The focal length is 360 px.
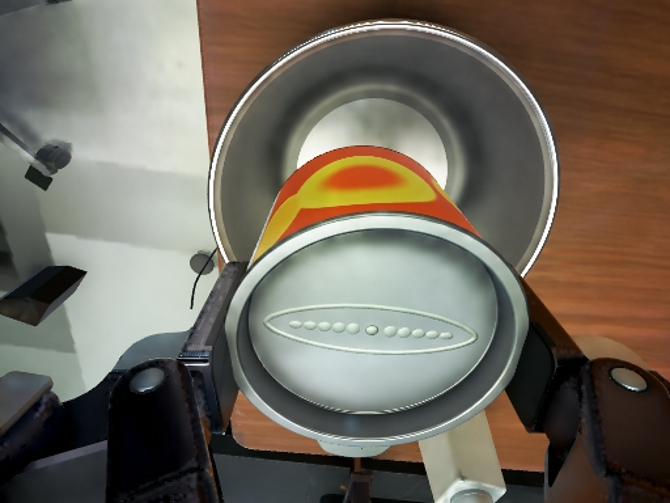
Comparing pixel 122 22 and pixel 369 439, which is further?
pixel 122 22

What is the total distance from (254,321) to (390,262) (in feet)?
0.113

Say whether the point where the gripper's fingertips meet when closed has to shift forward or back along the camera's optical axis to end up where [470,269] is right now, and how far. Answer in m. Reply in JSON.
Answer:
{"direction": "back", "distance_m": 0.031}

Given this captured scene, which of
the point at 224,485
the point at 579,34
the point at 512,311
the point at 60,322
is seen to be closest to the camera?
the point at 512,311

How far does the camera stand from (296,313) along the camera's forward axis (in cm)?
8.3

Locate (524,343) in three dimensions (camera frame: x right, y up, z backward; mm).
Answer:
(40, -20, -78)

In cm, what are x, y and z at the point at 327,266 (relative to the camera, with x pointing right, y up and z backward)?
(-0.2, -0.3, -7.7)

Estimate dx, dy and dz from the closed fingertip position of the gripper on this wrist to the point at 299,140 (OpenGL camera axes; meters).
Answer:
(-0.025, 0.058, -0.052)

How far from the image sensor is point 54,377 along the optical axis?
1.424 meters

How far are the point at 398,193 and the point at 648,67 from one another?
145 mm

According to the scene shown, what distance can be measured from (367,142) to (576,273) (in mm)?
132

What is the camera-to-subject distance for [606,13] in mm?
137

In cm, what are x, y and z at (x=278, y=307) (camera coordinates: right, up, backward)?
(-1.3, -1.3, -8.2)

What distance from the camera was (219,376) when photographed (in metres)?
0.072

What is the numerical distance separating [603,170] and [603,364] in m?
0.141

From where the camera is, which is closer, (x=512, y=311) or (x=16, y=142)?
(x=512, y=311)

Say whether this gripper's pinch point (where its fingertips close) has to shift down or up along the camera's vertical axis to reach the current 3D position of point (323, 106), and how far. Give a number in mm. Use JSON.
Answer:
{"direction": "up", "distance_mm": 70}

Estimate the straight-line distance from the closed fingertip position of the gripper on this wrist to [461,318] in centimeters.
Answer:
3.3

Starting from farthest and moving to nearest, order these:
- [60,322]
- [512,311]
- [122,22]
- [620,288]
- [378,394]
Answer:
[60,322] → [122,22] → [620,288] → [378,394] → [512,311]

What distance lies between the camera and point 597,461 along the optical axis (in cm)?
4.7

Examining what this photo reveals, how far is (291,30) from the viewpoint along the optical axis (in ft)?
0.467

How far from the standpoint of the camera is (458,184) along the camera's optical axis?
0.168 metres

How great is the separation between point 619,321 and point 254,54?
0.236 meters

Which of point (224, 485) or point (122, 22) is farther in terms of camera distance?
point (122, 22)

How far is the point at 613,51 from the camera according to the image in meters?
0.143

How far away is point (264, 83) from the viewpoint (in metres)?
0.106

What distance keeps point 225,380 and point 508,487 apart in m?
0.329
